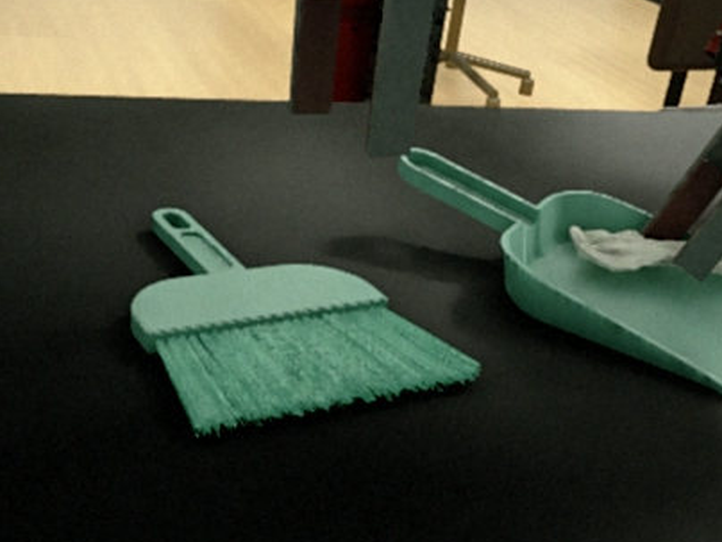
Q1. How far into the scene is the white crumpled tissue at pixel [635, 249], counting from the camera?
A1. About 613 millimeters.

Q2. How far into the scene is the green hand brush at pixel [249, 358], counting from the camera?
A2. About 479 millimeters.

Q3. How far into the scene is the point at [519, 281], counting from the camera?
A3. About 567 millimeters.

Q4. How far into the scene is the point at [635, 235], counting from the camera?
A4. About 635 millimeters.

